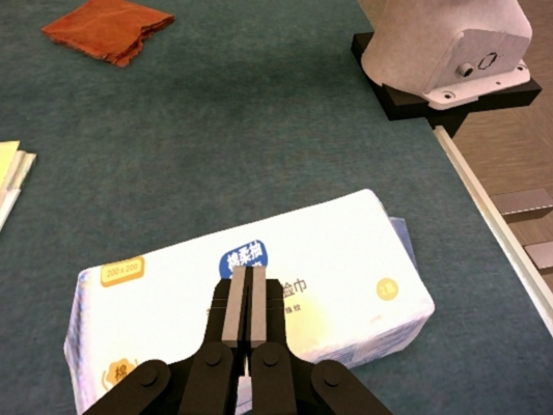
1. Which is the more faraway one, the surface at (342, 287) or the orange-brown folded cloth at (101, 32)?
orange-brown folded cloth at (101, 32)
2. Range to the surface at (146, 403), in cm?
9
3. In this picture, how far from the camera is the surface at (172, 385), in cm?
10
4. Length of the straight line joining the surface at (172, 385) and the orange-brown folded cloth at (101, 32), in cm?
60
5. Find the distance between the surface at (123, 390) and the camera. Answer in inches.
4
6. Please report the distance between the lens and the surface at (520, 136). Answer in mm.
1464
